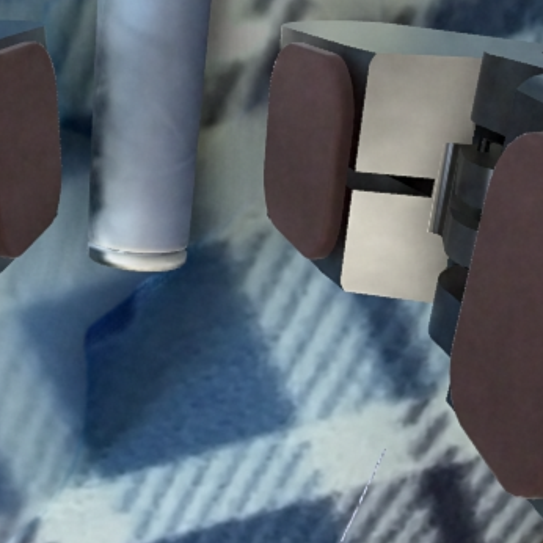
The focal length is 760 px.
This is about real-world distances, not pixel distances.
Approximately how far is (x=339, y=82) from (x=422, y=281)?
1.18 inches

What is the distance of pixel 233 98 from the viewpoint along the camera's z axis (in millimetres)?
167

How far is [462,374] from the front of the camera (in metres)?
0.08

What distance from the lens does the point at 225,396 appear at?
0.18 m

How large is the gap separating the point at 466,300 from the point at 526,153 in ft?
0.05

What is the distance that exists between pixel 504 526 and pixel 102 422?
108mm

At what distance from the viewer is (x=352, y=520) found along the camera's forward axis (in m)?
0.19

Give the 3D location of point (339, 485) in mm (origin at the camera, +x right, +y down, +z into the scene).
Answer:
(17, 55, 194)

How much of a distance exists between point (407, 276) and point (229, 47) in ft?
0.24

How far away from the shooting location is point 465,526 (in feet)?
0.66

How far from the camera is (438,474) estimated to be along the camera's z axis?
0.646ft

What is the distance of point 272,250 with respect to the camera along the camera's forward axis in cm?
17.6

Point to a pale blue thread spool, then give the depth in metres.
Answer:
(159, 116), 0.146 metres

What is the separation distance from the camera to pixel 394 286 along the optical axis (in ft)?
0.38

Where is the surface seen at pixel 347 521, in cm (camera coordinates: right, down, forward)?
(2.0, 6.5, 19.7)
